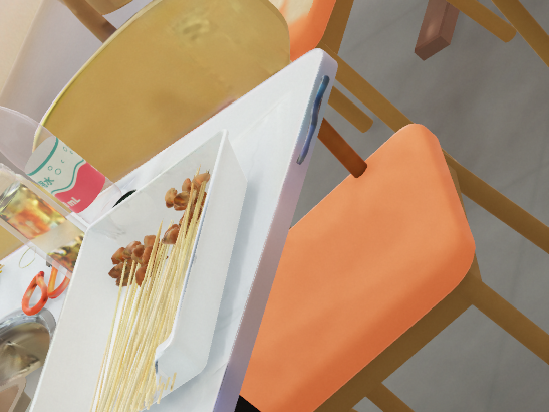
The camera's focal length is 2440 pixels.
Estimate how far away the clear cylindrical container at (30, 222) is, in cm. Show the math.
True size ≈ 6.5 cm
Edge pixels: (18, 239), (50, 198)
Size in the image = sqrt((50 - 18)^2 + (239 - 198)^2) = 52 px
Distance = focal length * true size / size in the image = 2440 * 6.5 / 52 = 305.0 cm
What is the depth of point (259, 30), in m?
3.301
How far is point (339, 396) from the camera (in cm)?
324.9
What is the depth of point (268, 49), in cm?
332.4
